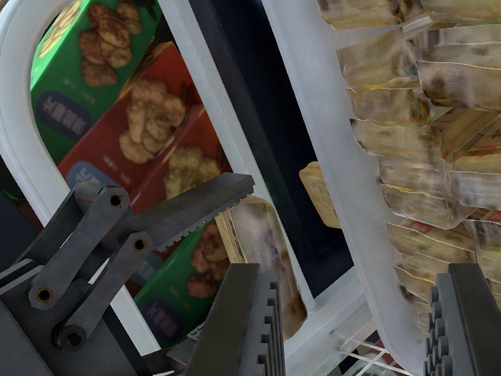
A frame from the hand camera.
**Question:** Does the point at (x=490, y=194) lie on the left-hand or right-hand side of the gripper? Tell me briefly.
**Answer:** Relative to the gripper, the point at (x=490, y=194) is on the right.

**Question:** How close are the fingertips to the point at (x=415, y=208), distance-wise? Tell me briefly.
**Answer:** The separation between the fingertips and the point at (x=415, y=208) measures 0.263 m.

**Question:** How far in front of the end effector tip, along its axis, is the point at (x=490, y=194)? Tell me briefly.
**Answer:** The axial distance from the jaws to the point at (x=490, y=194) is 0.202 m.

